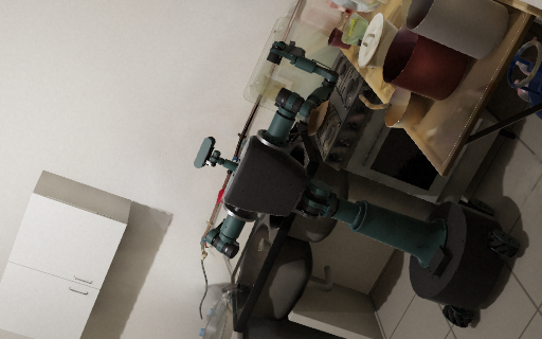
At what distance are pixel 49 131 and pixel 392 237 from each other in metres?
1.946

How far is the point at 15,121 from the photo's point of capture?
3.965m

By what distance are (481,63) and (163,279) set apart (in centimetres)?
274.1

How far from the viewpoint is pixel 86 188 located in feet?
13.526

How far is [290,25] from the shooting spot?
384.0 centimetres

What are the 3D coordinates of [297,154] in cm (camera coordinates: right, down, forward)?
(15.1, -8.6, 409.0)

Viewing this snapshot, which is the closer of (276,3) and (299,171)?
(299,171)

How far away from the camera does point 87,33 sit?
12.462 ft

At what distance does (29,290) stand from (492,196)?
2.553 m

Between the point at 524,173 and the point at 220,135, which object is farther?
the point at 220,135

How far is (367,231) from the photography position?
339.4 cm

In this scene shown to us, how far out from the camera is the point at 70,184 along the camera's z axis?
160.57 inches

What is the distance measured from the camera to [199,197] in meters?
4.251

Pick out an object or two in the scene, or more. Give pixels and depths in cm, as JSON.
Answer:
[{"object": "orange-brown pan", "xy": [414, 105], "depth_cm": 251.0}, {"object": "white oval lid", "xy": [373, 31], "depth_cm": 311.0}]

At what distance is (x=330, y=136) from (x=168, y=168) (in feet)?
3.395

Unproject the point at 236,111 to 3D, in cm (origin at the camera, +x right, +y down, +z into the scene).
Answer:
(-19.0, -31.9, 404.8)

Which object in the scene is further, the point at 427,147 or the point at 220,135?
the point at 220,135

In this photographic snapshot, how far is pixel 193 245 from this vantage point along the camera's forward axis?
438.1cm
